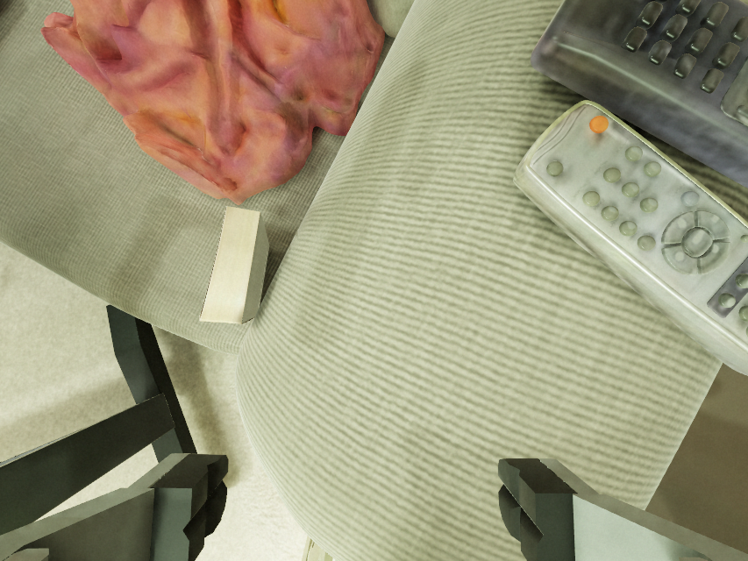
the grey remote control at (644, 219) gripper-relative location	right 125 mm, up 88 mm, forward 37 mm
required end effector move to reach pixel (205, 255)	left 238 mm, up 121 mm, forward 334 mm
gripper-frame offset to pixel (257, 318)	left 105 mm, up 34 mm, forward 197 mm
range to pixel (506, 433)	143 mm
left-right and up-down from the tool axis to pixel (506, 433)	right 73 mm, down 16 mm
